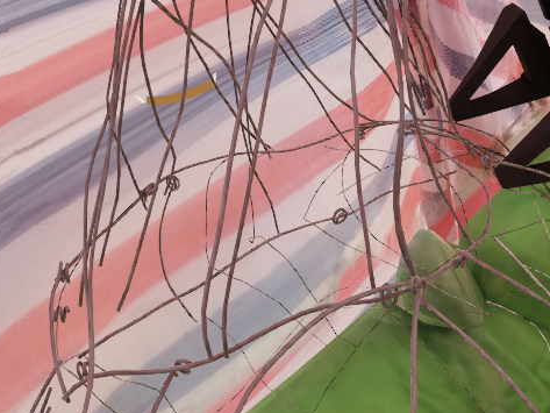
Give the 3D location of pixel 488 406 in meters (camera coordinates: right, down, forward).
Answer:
(0.183, 0.171, 0.415)

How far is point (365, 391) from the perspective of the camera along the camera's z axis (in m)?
0.446

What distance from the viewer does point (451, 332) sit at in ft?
1.584

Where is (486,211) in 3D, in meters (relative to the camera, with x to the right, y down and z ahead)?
(0.227, 0.004, 0.548)

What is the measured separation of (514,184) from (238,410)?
20.4 centimetres

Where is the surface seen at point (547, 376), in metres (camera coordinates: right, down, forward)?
(0.246, 0.153, 0.428)

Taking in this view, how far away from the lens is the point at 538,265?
0.472 m

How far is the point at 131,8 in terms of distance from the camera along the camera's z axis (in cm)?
10.8

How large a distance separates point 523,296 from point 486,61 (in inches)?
10.92

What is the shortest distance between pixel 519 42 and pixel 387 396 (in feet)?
1.004

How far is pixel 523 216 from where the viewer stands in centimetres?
53.3

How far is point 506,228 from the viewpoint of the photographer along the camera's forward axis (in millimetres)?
521

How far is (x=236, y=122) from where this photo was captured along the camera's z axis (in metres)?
0.123

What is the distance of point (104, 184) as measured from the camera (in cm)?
12.7

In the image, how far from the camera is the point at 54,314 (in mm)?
158
